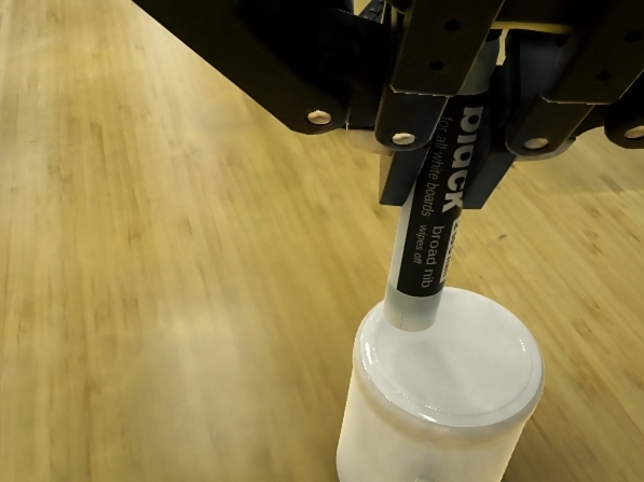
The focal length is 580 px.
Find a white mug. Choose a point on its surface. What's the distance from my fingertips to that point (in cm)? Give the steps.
Where the fingertips would meet: pixel (429, 175), depth ≈ 16.8 cm
White mug: pixel (399, 416), depth ≈ 18.9 cm
Ahead = object depth - fingertip depth = 18.9 - 16.8 = 2.1 cm
Right of the fingertips ≈ -0.6 cm
Down from the fingertips ≈ 7.3 cm
Total distance = sqrt(ahead^2 + right^2 + down^2) = sqrt(2.1^2 + (-0.6)^2 + 7.3^2) = 7.6 cm
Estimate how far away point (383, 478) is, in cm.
21.8
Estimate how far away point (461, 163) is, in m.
0.148
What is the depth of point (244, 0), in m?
0.092
